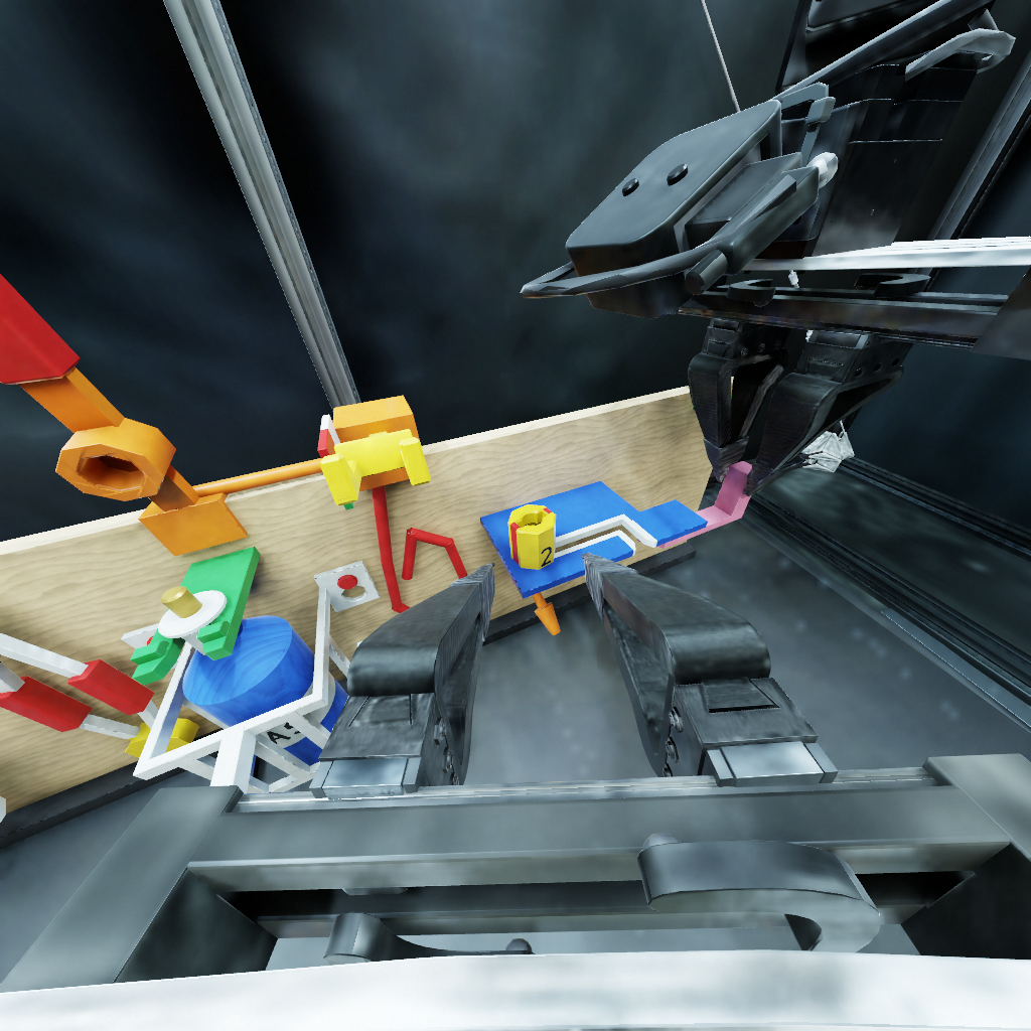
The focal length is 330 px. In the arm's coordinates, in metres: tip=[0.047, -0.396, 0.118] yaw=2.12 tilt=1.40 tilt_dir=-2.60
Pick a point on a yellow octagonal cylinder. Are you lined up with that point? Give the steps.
Yellow octagonal cylinder: pixel (541, 542)
Where the gripper would land if it went straight down: (541, 706)
Offset right in the image ~ 0.003 m
Offset up in the image ~ 0.020 m
Image right, in the arm's axes = (cos(yaw), sin(yaw)) = (cos(2.12), sin(2.12)) = (-0.522, 0.853)
Image up, in the arm's axes = (-sin(yaw), cos(yaw)) = (-0.853, -0.522)
Move = offset right * image right + offset up * image up = 0.003 * (-0.522, 0.853) + 0.020 * (-0.853, -0.522) = (-0.019, -0.008) m
Target = tip + move = (0.047, -0.396) + (-0.019, -0.008) = (0.028, -0.404) m
Distance to move = sqrt((-0.019)**2 + (-0.008)**2) = 0.021 m
Lined up (within 0.02 m)? 0.021 >= 0.02, so no
